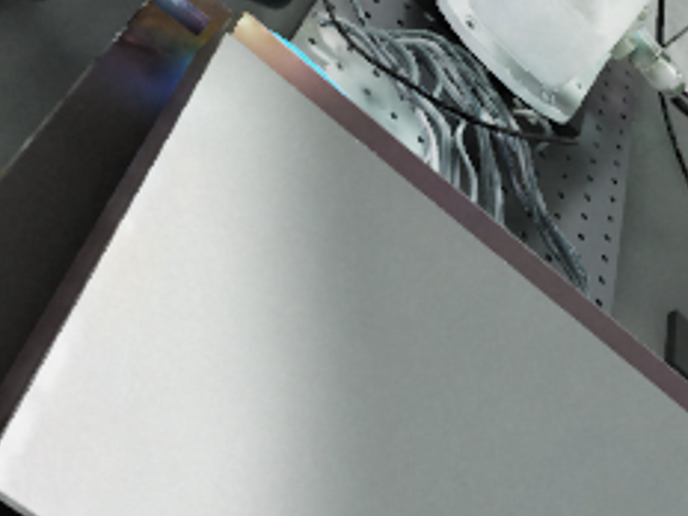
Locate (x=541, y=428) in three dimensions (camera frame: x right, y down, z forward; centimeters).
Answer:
(8.3, 7.1, 48.3)

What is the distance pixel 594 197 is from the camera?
34.75 inches

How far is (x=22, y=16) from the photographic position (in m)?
0.585

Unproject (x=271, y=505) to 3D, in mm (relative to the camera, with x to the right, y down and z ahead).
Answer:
(-24, 80, 364)

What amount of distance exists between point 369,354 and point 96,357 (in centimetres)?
12.3

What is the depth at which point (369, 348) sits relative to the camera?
43.3 cm

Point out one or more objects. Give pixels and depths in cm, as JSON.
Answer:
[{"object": "grey-topped box", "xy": [478, 446], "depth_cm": 44.9}]

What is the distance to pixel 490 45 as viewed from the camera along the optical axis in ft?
2.645

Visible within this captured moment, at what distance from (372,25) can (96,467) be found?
0.526m

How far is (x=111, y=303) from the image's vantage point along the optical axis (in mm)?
359

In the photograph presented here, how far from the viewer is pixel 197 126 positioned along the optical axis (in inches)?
16.88

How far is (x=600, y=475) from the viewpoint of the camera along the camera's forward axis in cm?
49.4

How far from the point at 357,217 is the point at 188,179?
8.7 cm

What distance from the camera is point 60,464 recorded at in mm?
319
